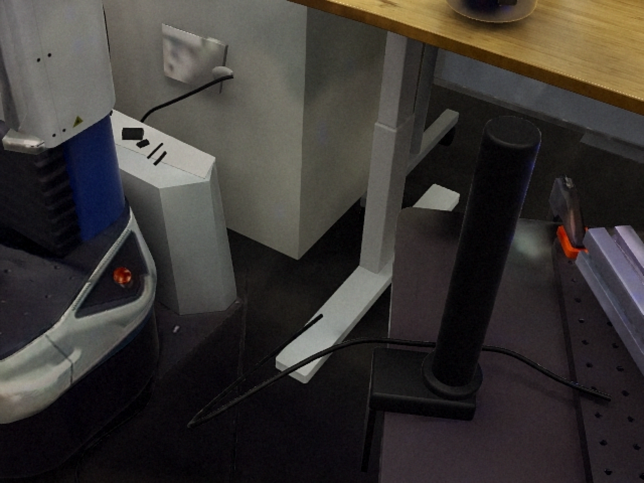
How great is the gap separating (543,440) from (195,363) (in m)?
1.062

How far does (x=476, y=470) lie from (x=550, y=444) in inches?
2.66

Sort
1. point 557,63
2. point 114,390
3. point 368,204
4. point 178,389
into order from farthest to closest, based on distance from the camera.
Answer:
1. point 368,204
2. point 178,389
3. point 114,390
4. point 557,63

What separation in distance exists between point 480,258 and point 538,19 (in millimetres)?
550

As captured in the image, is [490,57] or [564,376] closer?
[564,376]

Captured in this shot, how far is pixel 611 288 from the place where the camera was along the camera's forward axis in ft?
2.210

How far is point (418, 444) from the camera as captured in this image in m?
0.597

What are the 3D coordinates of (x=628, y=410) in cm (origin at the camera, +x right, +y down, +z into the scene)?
(24.5, 13.5, 61.2)

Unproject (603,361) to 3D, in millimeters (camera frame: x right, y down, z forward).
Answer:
(238, 102, 648)

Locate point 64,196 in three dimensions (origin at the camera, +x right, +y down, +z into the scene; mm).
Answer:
(-413, -72, 1229)

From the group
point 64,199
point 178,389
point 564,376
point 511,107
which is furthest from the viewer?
point 511,107

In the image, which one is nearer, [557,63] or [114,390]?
[557,63]

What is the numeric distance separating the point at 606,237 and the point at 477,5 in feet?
1.139

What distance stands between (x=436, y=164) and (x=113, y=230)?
3.522 feet

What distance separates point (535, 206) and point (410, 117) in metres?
0.662

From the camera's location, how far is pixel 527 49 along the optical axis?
2.921 ft

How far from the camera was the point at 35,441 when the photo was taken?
1.253 meters

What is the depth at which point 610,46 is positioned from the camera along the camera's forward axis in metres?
0.905

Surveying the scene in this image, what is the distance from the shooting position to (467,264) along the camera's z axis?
520mm

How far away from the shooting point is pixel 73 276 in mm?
1251

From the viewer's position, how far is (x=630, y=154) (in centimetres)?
167.0

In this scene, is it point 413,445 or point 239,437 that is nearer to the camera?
point 413,445

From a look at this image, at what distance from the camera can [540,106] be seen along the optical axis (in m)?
1.762
